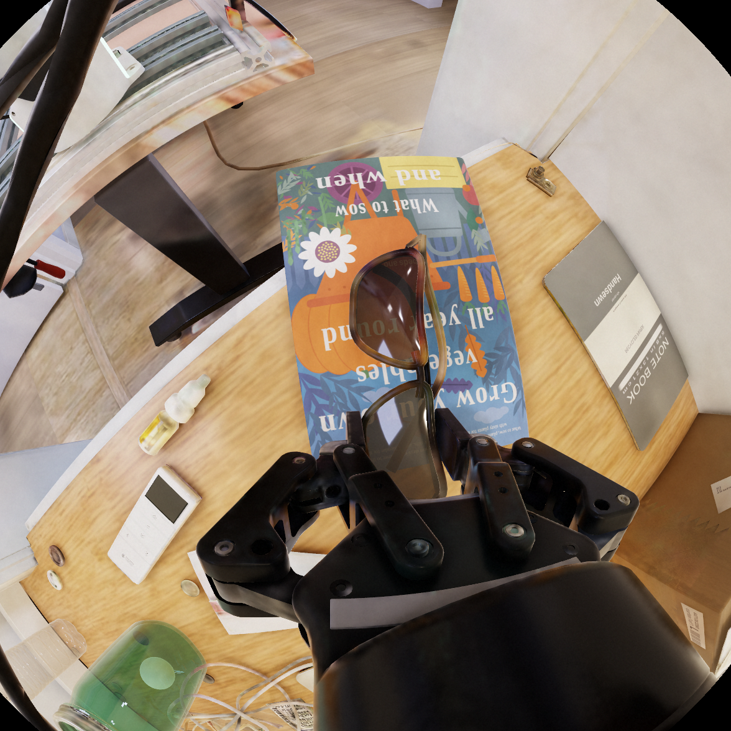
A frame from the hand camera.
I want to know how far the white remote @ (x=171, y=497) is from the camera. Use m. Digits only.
0.219
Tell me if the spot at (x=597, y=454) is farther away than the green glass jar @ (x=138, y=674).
Yes
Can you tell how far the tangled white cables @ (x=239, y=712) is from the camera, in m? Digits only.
0.160
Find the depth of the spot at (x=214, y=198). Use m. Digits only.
1.006
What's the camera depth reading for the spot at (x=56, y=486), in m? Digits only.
0.232
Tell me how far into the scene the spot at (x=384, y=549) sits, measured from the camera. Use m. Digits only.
0.073
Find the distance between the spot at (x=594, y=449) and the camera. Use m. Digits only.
0.254
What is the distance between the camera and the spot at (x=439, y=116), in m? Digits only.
0.337
